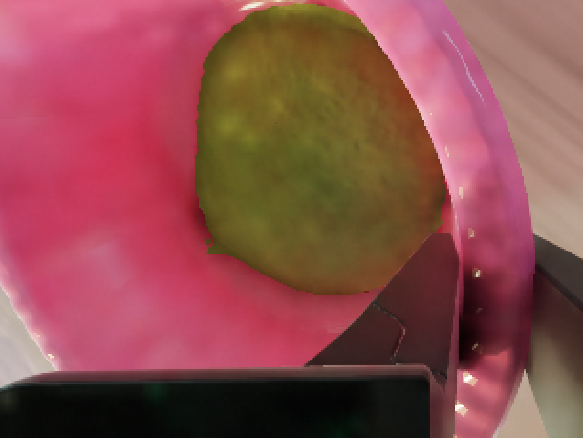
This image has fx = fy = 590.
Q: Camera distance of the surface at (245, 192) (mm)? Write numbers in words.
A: One hundred sixty-five millimetres
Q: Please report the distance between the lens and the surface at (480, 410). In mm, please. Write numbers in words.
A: Ninety-four millimetres
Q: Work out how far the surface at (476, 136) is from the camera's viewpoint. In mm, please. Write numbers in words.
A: Seventy-seven millimetres
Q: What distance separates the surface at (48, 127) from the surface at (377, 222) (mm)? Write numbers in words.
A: Eighty-nine millimetres
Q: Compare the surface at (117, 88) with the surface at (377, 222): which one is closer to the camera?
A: The surface at (377, 222)
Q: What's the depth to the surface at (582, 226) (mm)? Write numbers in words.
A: One hundred eighty-two millimetres
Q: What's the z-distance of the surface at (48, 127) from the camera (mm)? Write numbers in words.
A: One hundred sixty-four millimetres
